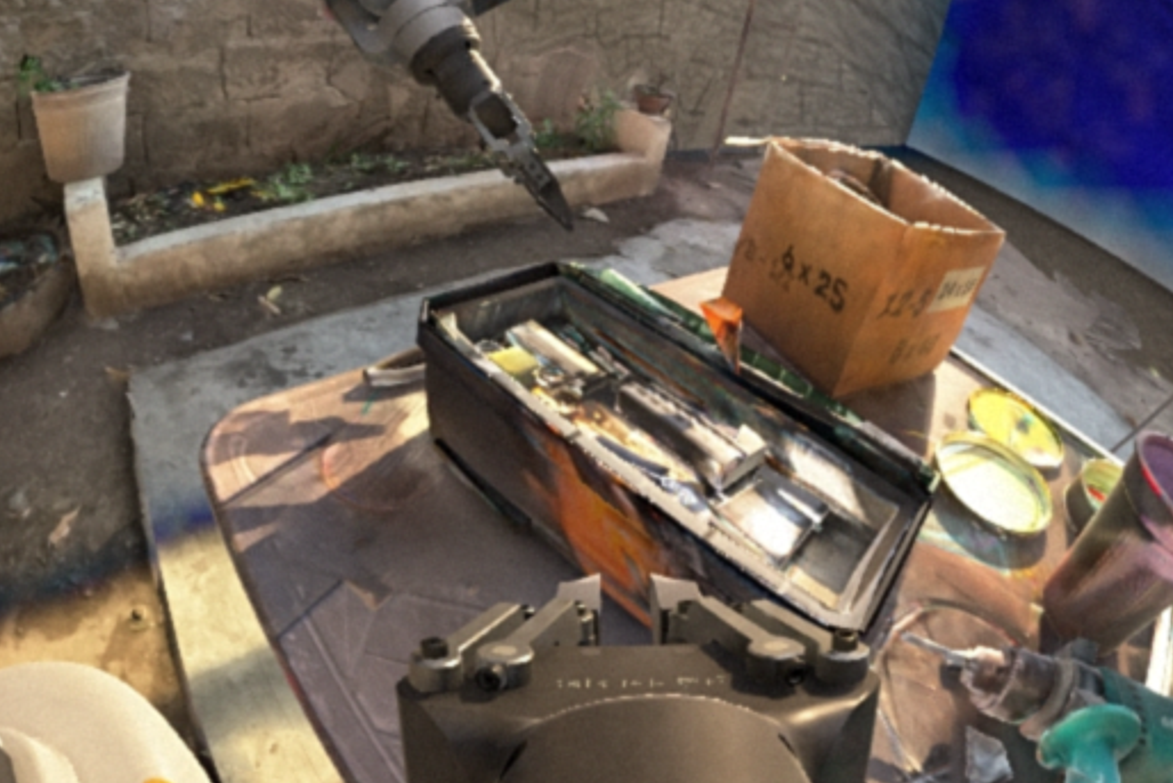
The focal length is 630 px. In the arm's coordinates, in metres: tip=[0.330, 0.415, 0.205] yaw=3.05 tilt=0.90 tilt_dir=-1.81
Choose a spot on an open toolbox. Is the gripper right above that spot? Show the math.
Open toolbox: pixel (532, 494)
Spot straight below the gripper: (570, 714)
Offset right in the image ≈ -0.032 m
Offset up in the image ≈ 0.122 m
Image right, in the arm's axes = (cos(yaw), sin(yaw)) = (cos(3.05), sin(3.05)) = (-0.996, 0.091)
Image up, in the arm's axes = (-sin(yaw), cos(yaw)) = (-0.091, -0.996)
Move = offset right × image right + offset up × image up = -0.032 × (-0.996, 0.091) + 0.122 × (-0.091, -0.996) = (0.021, -0.124) m
New position = tip + move = (0.330, 0.415) + (0.021, -0.124) = (0.351, 0.291) m
Length of the move = √(0.021² + (-0.124)²) = 0.126 m
Lined up (within 0.02 m)? 0.126 ≥ 0.02, so no
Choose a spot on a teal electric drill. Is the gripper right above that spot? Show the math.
Teal electric drill: pixel (1144, 749)
Spot straight below the gripper: (570, 714)
Offset right in the image ≈ 0.326 m
Offset up in the image ≈ -0.087 m
Image right, in the arm's axes = (cos(yaw), sin(yaw)) = (cos(3.05), sin(3.05)) = (-0.996, 0.091)
Image up, in the arm's axes = (-sin(yaw), cos(yaw)) = (-0.091, -0.996)
Move = offset right × image right + offset up × image up = 0.326 × (-0.996, 0.091) + (-0.087) × (-0.091, -0.996) = (-0.317, 0.116) m
New position = tip + move = (0.330, 0.415) + (-0.317, 0.116) = (0.013, 0.531) m
Length of the move = √((-0.317)² + 0.116²) = 0.338 m
Lined up (within 0.02 m)? 0.338 ≥ 0.02, so no
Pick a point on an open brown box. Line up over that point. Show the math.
Open brown box: pixel (834, 263)
Spot straight below the gripper: (570, 714)
Offset right in the image ≈ 0.204 m
Offset up in the image ≈ 0.349 m
Image right, in the arm's axes = (cos(yaw), sin(yaw)) = (cos(3.05), sin(3.05)) = (-0.996, 0.091)
Image up, in the arm's axes = (-sin(yaw), cos(yaw)) = (-0.091, -0.996)
Move = offset right × image right + offset up × image up = 0.204 × (-0.996, 0.091) + 0.349 × (-0.091, -0.996) = (-0.235, -0.329) m
New position = tip + move = (0.330, 0.415) + (-0.235, -0.329) = (0.095, 0.086) m
Length of the move = √((-0.235)² + (-0.329)²) = 0.404 m
Lined up already (within 0.02 m)? 0.404 ≥ 0.02, so no
